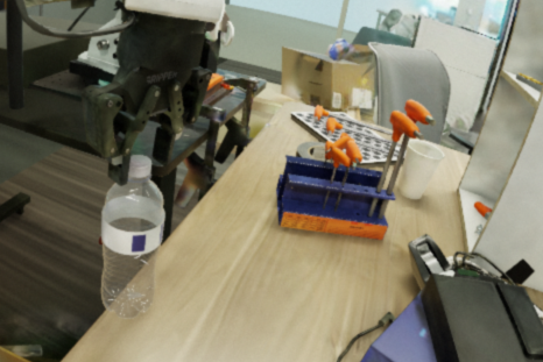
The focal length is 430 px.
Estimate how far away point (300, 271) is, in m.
0.608
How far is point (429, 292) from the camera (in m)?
0.441
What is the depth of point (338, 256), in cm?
65.0
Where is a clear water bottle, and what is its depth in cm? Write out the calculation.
Pixel: (125, 279)
Edge pixels: (102, 245), (160, 245)
Size in the image = 160 - 102 = 58 px
Actual size: about 6.3 cm
Distance from the camera = focal length * actual size / size in the image = 430 * 6.3 / 58 = 46.7 cm
